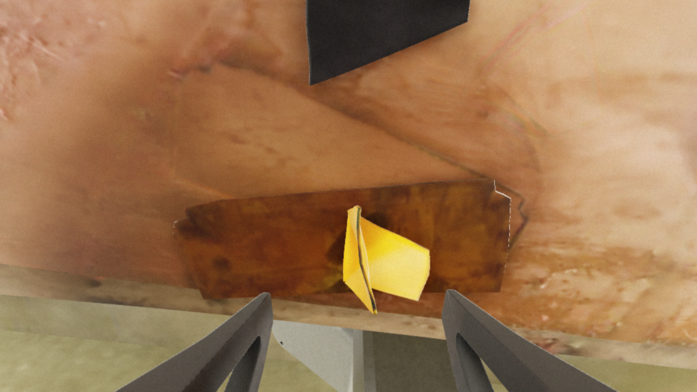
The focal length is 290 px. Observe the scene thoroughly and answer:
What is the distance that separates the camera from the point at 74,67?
120 millimetres

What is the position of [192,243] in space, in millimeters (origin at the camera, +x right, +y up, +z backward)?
(-82, -25, -151)

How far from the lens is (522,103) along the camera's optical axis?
0.121 m

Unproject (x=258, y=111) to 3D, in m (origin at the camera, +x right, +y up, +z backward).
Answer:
(-0.039, 0.037, -0.125)

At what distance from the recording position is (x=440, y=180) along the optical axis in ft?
0.445

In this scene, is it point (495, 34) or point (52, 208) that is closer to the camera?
point (495, 34)

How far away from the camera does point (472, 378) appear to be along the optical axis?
8.7 centimetres

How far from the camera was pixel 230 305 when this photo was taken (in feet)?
0.630

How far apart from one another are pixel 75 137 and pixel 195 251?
75mm

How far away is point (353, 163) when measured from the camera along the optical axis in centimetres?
13.3

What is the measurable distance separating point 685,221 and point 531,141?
9.4 cm

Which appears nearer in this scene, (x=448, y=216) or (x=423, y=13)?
(x=423, y=13)

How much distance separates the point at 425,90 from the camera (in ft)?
0.394

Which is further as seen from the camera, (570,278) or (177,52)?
(570,278)

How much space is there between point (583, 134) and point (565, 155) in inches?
0.42

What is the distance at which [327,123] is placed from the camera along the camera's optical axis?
126 millimetres

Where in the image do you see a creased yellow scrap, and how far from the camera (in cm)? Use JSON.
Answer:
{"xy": [365, 240], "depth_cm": 14.0}

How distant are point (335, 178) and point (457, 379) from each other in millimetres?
91
